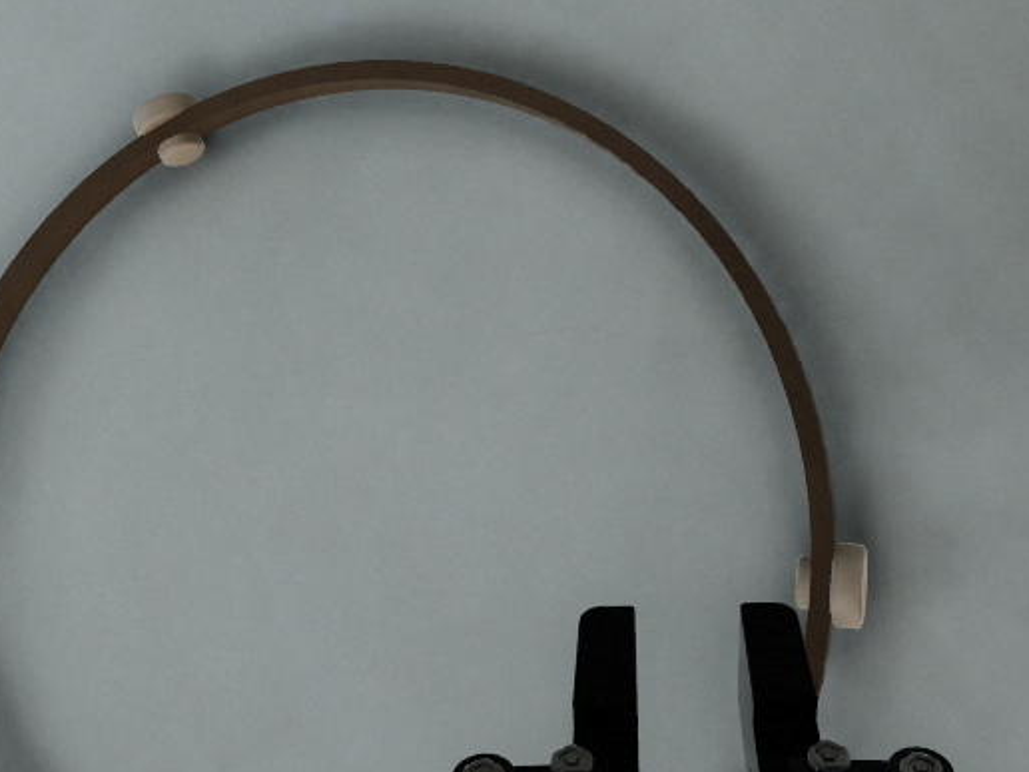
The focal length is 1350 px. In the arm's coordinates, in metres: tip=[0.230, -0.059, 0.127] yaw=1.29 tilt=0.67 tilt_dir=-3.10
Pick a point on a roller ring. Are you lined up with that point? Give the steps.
Roller ring: at (168, 136)
Going straight down, the gripper lands at: (737, 621)
Gap right in the image ≈ -0.108 m
Gap up in the image ≈ 0.094 m
Image right, in the arm's axes = (cos(yaw), sin(yaw)) = (cos(1.29), sin(1.29)) = (0.277, 0.961)
Image up, in the arm's axes = (-sin(yaw), cos(yaw)) = (-0.961, 0.277)
Move = gap right × image right + gap up × image up = -0.108 × (0.277, 0.961) + 0.094 × (-0.961, 0.277) = (-0.120, -0.078) m
New position = tip + move = (0.230, -0.059) + (-0.120, -0.078) = (0.110, -0.137) m
Length of the move = √((-0.120)² + (-0.078)²) = 0.143 m
Lined up (within 0.02 m)? 0.143 ≥ 0.02, so no
